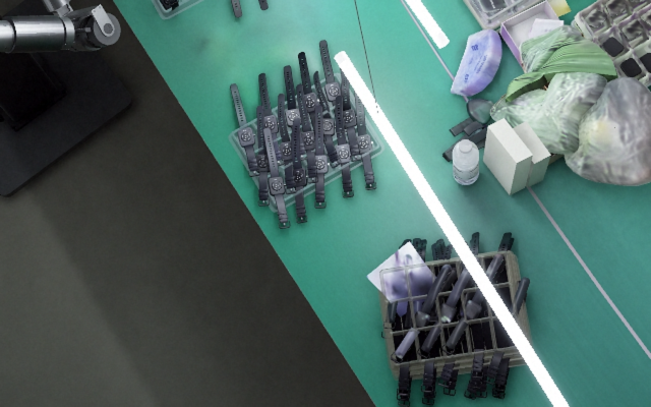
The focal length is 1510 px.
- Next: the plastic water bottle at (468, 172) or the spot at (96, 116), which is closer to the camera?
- the plastic water bottle at (468, 172)
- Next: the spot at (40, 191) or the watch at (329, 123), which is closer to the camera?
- the watch at (329, 123)
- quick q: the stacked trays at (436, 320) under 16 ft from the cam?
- yes
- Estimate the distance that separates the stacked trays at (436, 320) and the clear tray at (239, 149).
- 2.1 ft
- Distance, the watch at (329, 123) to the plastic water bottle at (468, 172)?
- 1.2 ft
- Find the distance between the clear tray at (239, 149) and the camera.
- 11.8 ft
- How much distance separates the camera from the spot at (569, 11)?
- 11.9 ft
